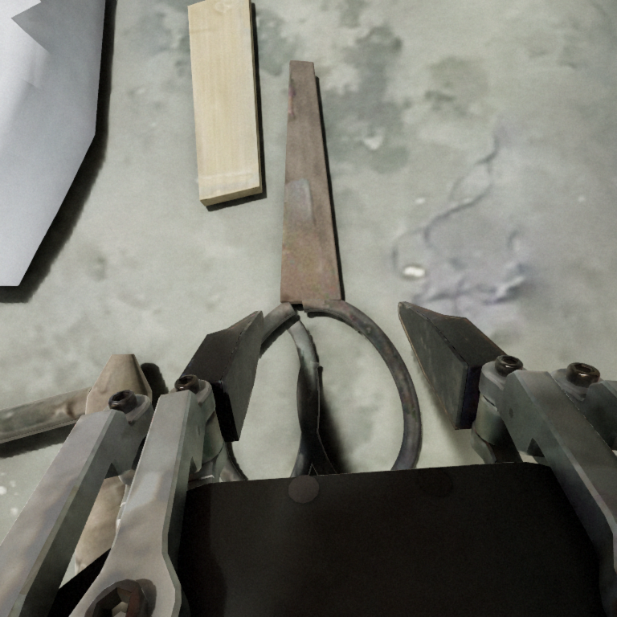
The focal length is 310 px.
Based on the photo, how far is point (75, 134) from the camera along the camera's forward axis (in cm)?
17.9

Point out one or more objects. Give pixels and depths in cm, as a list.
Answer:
- small wooden strip [230, 169]: 17.7 cm
- scissors [311, 259]: 16.9 cm

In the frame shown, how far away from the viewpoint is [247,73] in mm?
181

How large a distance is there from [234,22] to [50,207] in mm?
153

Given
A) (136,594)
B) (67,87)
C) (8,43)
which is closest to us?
(136,594)

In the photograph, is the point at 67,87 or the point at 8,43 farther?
the point at 67,87

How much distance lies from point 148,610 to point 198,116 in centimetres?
21.0

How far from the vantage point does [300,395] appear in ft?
0.538

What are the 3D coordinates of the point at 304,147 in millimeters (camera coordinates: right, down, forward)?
(-2, -90, 175)

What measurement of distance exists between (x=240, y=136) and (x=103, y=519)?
20.3 cm

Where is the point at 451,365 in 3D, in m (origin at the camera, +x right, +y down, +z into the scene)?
(0.038, 0.015, 0.083)

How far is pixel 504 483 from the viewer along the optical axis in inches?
1.77

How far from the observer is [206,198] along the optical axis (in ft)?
0.577

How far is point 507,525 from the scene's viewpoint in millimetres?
40

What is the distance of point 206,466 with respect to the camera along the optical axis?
73 millimetres

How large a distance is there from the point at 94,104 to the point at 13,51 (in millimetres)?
43

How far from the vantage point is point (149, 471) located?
0.044 m
